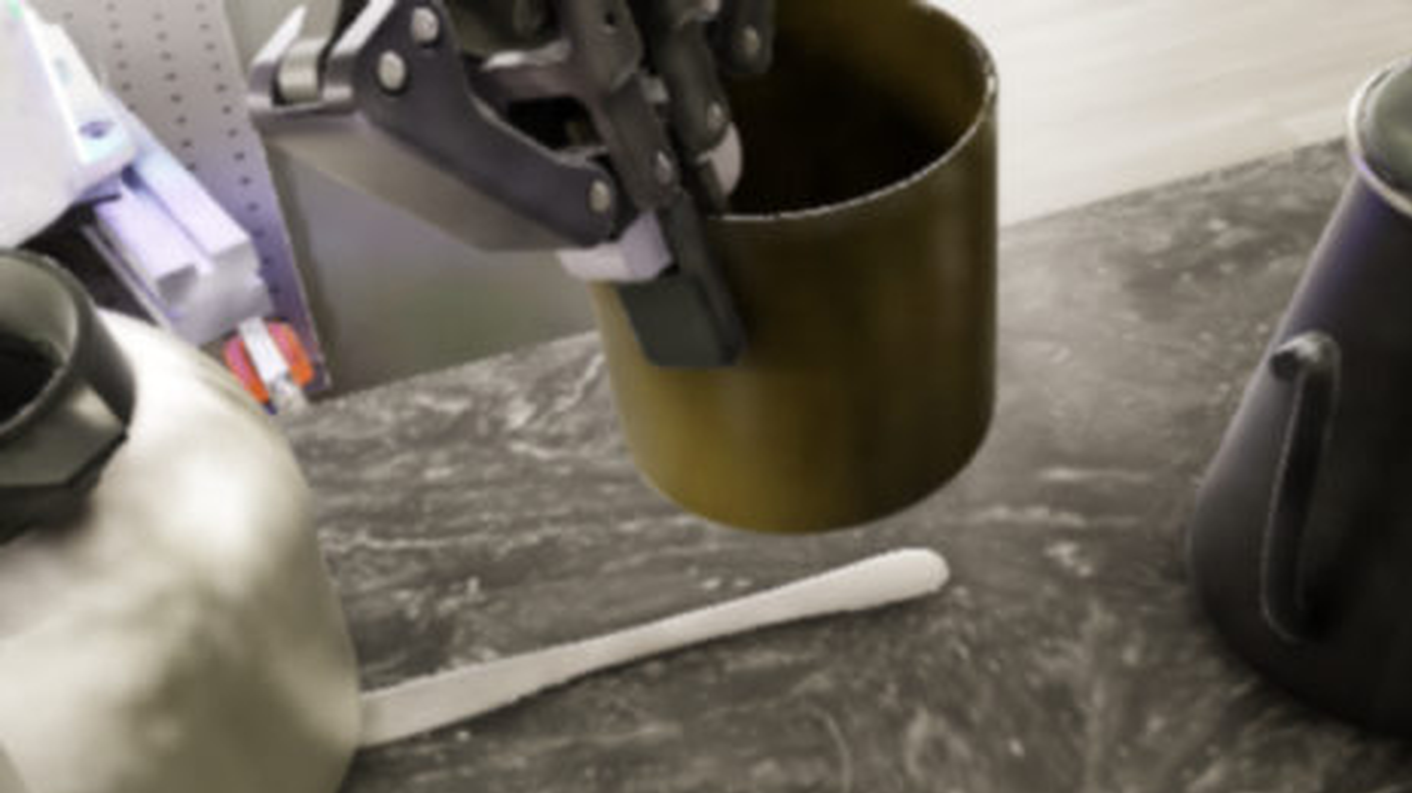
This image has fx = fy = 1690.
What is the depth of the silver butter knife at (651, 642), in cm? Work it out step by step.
True span: about 18.5 cm
Edges: (360, 722), (945, 563)
Span in pixels = sqrt((945 - 360)^2 + (722 - 563)^2) = 606 px
Depth = focal length * true span / span in pixels = 1690 * 18.5 / 606 = 51.6 cm
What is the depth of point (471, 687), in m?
0.51
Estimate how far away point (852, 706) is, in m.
0.50
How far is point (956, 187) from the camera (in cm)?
32.6
